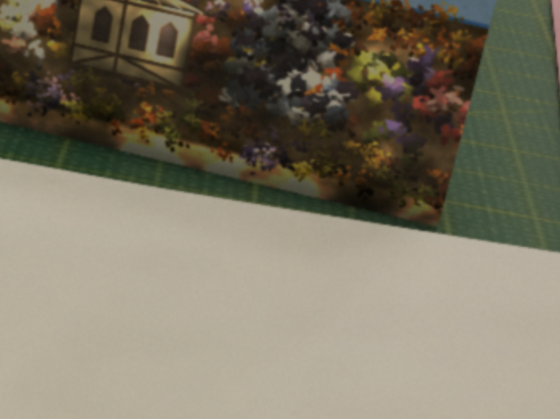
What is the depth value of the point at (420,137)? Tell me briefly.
The depth at the point at (420,137) is 447 mm.

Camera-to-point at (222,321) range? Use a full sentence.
The distance from the camera to the point at (222,321) is 377 mm.

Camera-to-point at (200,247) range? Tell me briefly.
The point at (200,247) is at a depth of 409 mm.

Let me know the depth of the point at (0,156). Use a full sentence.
The range from the camera to the point at (0,156) is 443 mm.

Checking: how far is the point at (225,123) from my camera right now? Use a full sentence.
The distance from the camera to the point at (225,123) is 453 mm.

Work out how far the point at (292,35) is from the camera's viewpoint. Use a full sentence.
The camera is separated from the point at (292,35) by 442 mm.

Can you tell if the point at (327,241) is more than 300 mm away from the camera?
yep

